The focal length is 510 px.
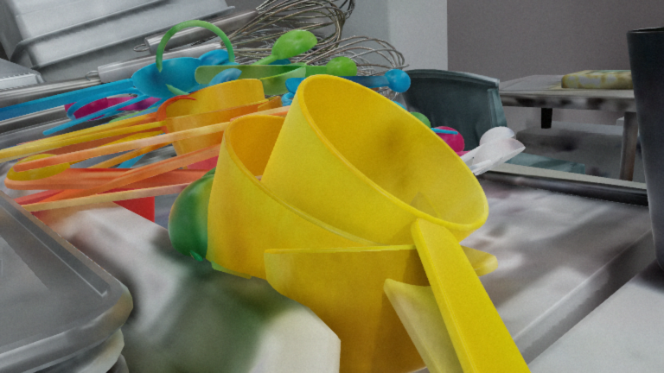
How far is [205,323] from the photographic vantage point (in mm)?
133

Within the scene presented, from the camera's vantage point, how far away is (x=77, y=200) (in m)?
0.22

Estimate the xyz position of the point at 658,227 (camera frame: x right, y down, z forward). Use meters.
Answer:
(0.152, 0.019, 0.238)

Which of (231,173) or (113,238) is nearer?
(231,173)

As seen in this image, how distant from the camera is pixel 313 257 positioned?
0.12 meters

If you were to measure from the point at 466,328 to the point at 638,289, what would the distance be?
0.17 metres

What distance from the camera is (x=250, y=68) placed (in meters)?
0.33

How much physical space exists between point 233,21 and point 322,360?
39.5cm

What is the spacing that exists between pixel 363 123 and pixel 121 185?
0.12 metres

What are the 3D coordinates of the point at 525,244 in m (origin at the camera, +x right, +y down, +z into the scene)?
(0.109, 0.033, 0.287)

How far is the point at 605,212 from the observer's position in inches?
12.78

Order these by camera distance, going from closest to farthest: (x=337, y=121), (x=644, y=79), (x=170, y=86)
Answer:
(x=337, y=121)
(x=644, y=79)
(x=170, y=86)

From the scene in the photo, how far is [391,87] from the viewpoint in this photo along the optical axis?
0.38 m

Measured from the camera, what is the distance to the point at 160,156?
41.1 cm

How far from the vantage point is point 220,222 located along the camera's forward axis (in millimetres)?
150

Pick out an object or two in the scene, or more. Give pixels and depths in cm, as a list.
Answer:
- green spoon (303,42): 36.5 cm
- big yellow cup (373,160): 19.5 cm
- metal whisk (338,27): 44.8 cm

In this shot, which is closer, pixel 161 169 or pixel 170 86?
pixel 161 169

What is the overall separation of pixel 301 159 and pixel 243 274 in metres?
0.04
